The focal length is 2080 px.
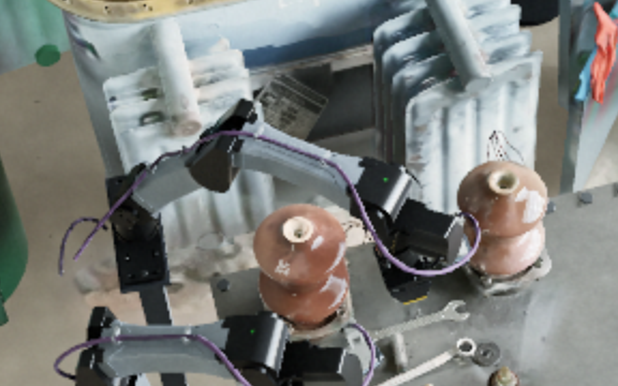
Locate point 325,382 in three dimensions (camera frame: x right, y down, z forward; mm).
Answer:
(20, 236, 2583)

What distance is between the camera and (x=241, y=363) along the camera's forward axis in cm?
255.2

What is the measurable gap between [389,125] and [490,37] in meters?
0.25

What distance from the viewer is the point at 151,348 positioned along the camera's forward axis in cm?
260.7

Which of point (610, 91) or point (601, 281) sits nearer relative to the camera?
point (601, 281)

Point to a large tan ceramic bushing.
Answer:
(513, 194)

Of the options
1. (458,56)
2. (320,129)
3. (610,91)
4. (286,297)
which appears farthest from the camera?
(610,91)

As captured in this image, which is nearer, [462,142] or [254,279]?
[254,279]

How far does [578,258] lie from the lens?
320.1cm

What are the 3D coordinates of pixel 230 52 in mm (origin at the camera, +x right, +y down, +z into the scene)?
(-130, -233, 3458)

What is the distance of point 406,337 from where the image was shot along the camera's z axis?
3.14 m

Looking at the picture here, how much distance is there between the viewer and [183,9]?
3.41m

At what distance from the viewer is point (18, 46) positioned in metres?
4.11

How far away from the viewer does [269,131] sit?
286.9cm

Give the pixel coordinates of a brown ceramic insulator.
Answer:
(299,294)

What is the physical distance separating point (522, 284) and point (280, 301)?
37.0cm

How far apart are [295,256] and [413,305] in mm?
279

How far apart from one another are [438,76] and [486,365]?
22.57 inches

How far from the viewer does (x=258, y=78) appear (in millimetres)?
3607
